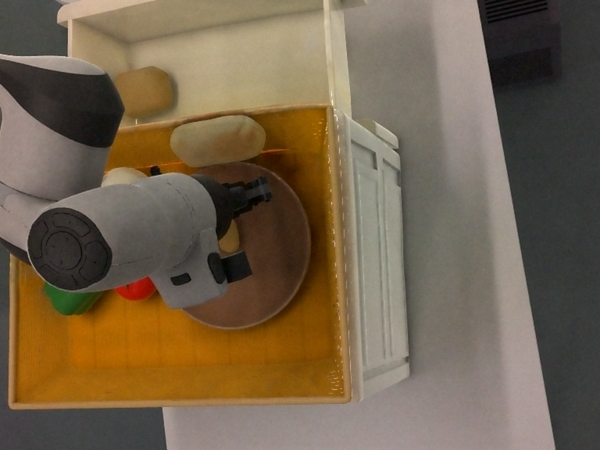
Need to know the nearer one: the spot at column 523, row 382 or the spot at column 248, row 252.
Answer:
The spot at column 248, row 252.
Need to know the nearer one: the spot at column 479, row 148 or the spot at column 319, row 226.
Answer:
The spot at column 319, row 226.
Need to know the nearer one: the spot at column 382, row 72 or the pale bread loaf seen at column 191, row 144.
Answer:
The pale bread loaf seen at column 191, row 144.
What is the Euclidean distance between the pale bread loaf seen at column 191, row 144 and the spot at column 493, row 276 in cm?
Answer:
Roughly 51 centimetres.
